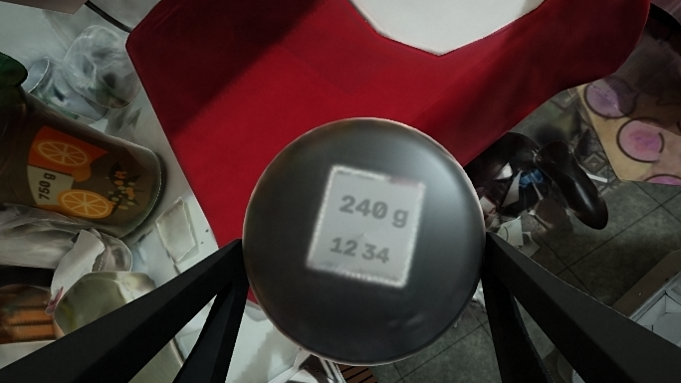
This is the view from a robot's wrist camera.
Operator: What's the distance to the point at 226,351 from the camera position (metres)? Format: JSON
Robot: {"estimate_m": 0.102}
Operator: How much distance lies between the point at 91,297 and the point at 123,100, point to point (metres)? Format: JSON
Robot: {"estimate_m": 0.335}
Operator: How far from the point at 118,74 is the point at 641,294 (metres)? Format: JSON
Robot: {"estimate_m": 1.183}
